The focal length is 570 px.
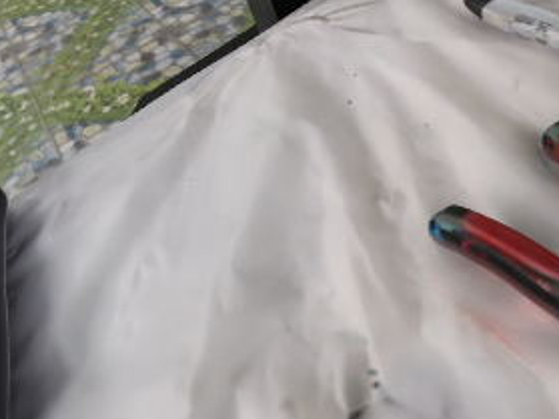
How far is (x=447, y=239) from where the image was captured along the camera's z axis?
174 mm

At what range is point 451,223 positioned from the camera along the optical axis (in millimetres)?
173

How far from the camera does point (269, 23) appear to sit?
701 millimetres

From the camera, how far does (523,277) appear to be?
157 mm

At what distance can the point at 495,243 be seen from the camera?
16.3 cm

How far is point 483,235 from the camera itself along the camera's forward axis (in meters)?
0.166
